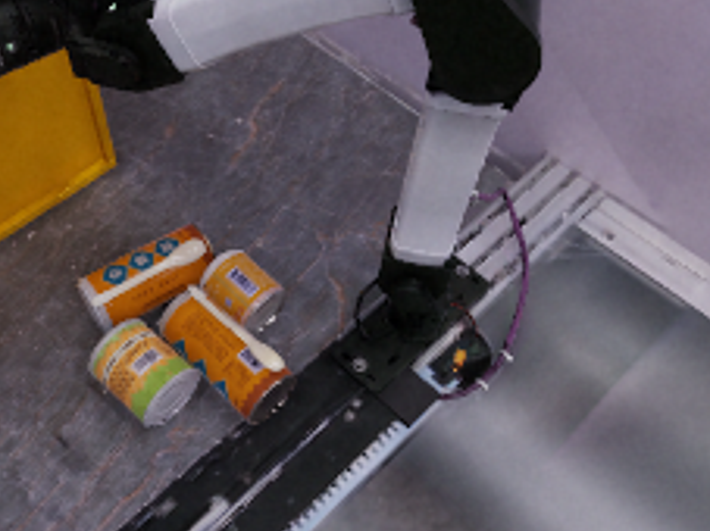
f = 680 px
Of pixel (26, 173) and pixel (136, 10), which lies nearer to the camera?
(A) pixel (26, 173) (B) pixel (136, 10)
B
Can you tell if pixel (317, 423) is closer to the camera than pixel (489, 248)?
(A) No (B) Yes
B
How far apart, point to point, are pixel (480, 238) and the orange canister @ (261, 388)?
(A) 36.2 cm (B) 18.6 cm
A
Is pixel (480, 238) farther from the camera than the small orange can @ (261, 304), or is it the other way around?
(A) pixel (480, 238) (B) the small orange can @ (261, 304)
A
